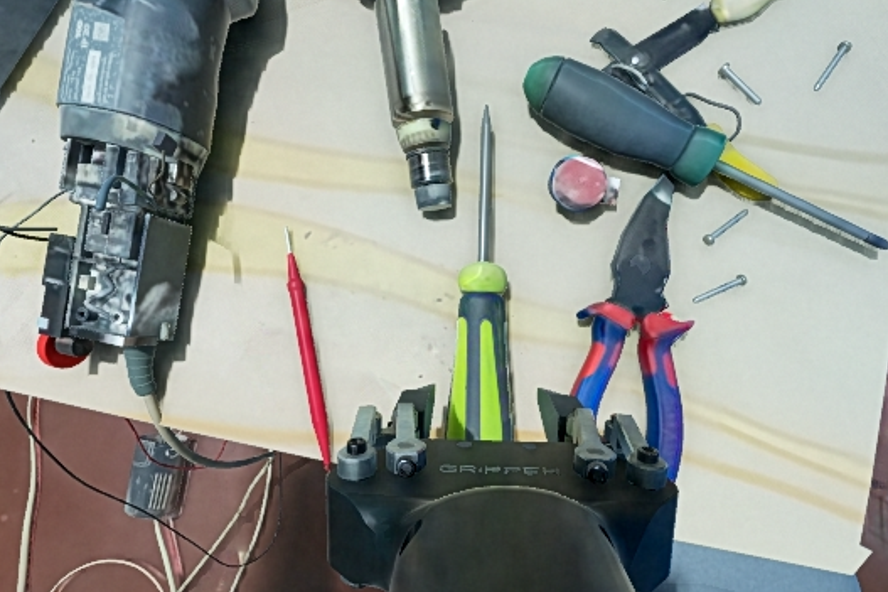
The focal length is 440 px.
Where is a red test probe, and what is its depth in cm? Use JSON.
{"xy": [304, 329], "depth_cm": 25.4}
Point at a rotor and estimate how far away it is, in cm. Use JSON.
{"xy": [401, 51], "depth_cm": 23.0}
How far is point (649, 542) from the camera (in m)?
0.106
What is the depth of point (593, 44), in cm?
26.8
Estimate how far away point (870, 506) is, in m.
0.745
